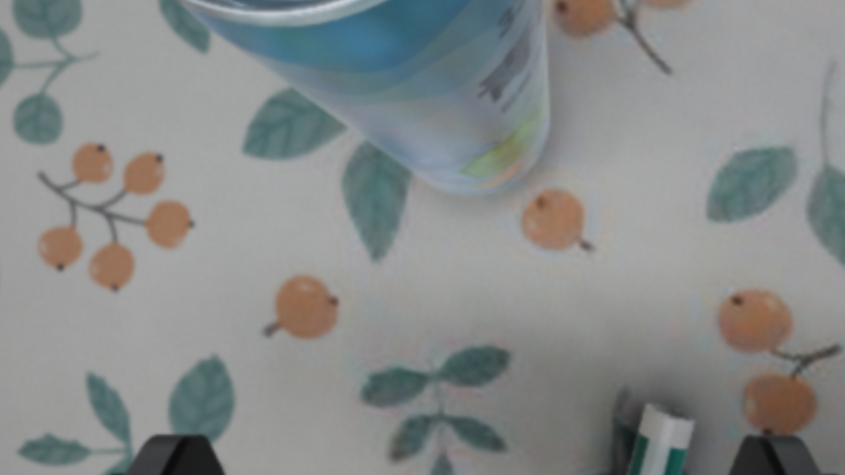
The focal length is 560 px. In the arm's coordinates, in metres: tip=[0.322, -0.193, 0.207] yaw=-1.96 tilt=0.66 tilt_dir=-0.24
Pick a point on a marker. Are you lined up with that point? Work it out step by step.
Marker: pixel (651, 445)
Going straight down, the gripper lands at: (519, 351)
Offset right in the picture ≈ 0.044 m
Offset up in the picture ≈ -0.028 m
Picture right, in the arm's axes = (cos(yaw), sin(yaw)) = (cos(-1.96), sin(-1.96)) = (-0.379, -0.925)
Picture up, in the arm's axes = (-sin(yaw), cos(yaw)) = (0.925, -0.379)
Move = offset right × picture right + offset up × picture up = 0.044 × (-0.379, -0.925) + (-0.028) × (0.925, -0.379) = (-0.043, -0.030) m
Target = tip + move = (0.322, -0.193) + (-0.043, -0.030) = (0.279, -0.223) m
Length of the move = √((-0.043)² + (-0.030)²) = 0.052 m
Lined up (within 0.02 m)? 0.052 ≥ 0.02, so no
